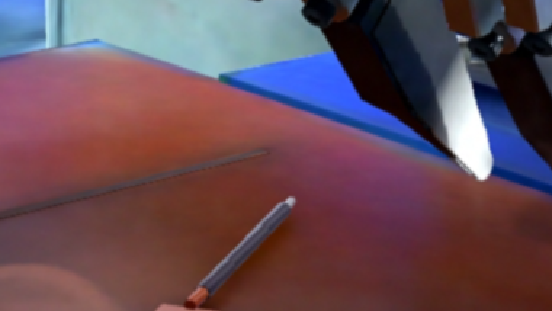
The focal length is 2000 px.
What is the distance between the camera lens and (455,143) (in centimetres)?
39.4

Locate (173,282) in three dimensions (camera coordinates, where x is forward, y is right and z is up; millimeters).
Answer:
(462, -24, -29)

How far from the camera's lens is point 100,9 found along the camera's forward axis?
0.948 m

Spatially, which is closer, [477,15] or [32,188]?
[477,15]

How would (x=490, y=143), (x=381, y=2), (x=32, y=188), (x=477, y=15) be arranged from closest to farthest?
(x=477, y=15), (x=381, y=2), (x=32, y=188), (x=490, y=143)

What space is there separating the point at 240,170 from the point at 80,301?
10.4 cm

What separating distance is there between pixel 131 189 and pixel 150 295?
77 mm

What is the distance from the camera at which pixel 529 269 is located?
0.473 metres

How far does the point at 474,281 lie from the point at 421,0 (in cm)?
11.0

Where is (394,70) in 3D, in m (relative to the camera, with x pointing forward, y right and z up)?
(0.371, 0.022, 0.016)

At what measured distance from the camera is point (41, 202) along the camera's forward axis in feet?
1.690

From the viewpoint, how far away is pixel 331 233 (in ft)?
1.627

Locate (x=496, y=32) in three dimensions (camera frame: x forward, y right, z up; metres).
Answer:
(0.336, 0.037, 0.021)

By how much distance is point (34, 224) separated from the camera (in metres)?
0.499

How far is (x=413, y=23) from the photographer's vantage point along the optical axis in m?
0.373

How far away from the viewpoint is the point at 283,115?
59.6 cm

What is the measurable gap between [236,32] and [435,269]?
44.2 centimetres

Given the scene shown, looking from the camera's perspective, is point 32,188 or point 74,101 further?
point 74,101

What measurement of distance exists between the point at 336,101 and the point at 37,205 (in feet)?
0.405

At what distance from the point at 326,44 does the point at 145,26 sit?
8.9 centimetres

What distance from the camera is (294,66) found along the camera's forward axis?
642 millimetres

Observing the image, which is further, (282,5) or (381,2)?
(282,5)

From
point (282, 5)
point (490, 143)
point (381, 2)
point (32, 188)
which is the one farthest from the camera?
point (282, 5)
